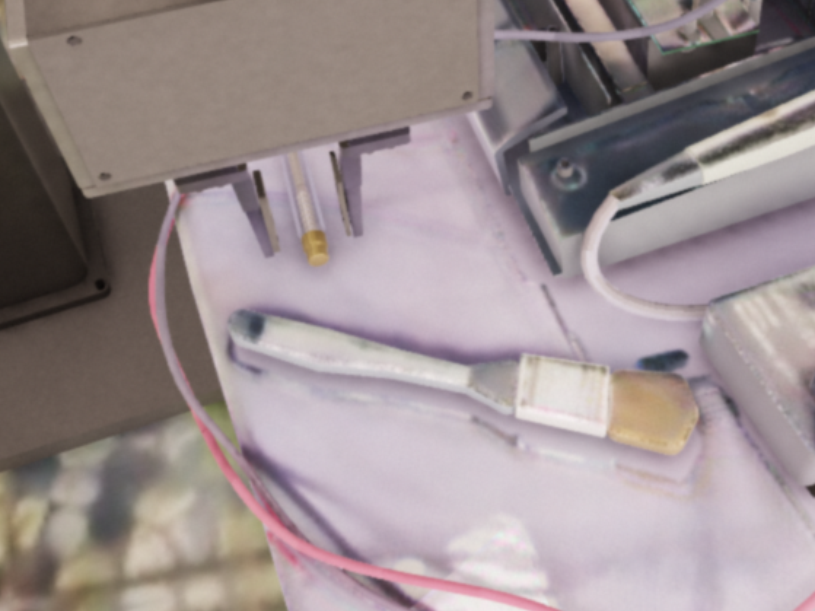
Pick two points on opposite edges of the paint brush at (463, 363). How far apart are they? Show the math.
Physical span ≈ 18.8 cm
Edge pixels: (237, 309), (697, 419)
Apparent span = √((697 - 237)² + (419 - 309)²) = 473 px
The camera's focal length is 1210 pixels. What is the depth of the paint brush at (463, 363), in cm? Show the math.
Distance = focal length × physical span / apparent span = 1210 × 18.8 / 473 = 48.1 cm
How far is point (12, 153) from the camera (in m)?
1.086
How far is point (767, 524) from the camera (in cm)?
44.8
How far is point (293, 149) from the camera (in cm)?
43.6
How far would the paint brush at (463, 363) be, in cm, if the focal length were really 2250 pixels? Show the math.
Distance = focal length × physical span / apparent span = 2250 × 18.8 / 473 = 89.4 cm
